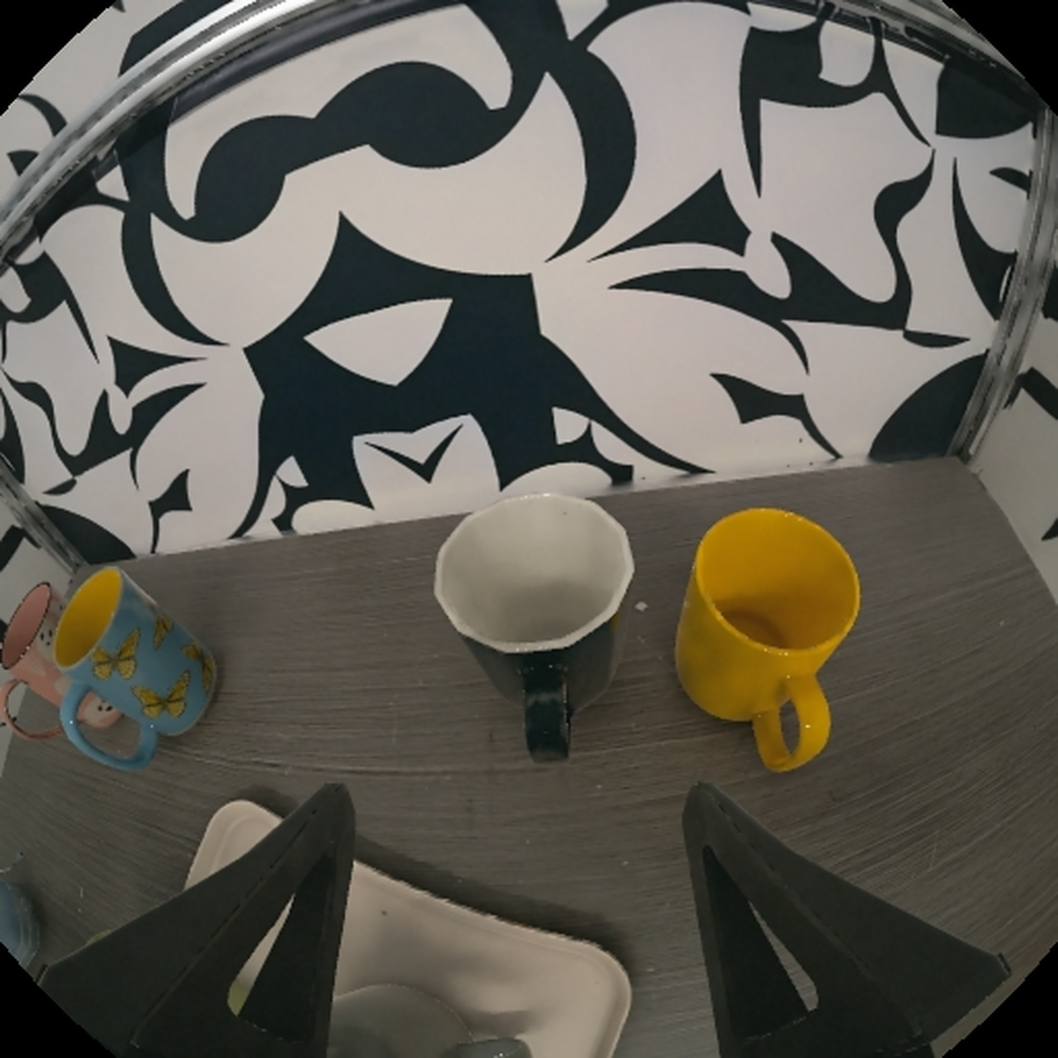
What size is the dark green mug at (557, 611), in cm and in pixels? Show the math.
Actual size ≈ 10.9 cm
Edge pixels: (493, 502), (605, 691)
Size in the image = sqrt((605 - 493)^2 + (691 - 502)^2) = 220 px
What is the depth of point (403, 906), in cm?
18.4
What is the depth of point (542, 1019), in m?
0.135
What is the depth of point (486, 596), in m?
0.245
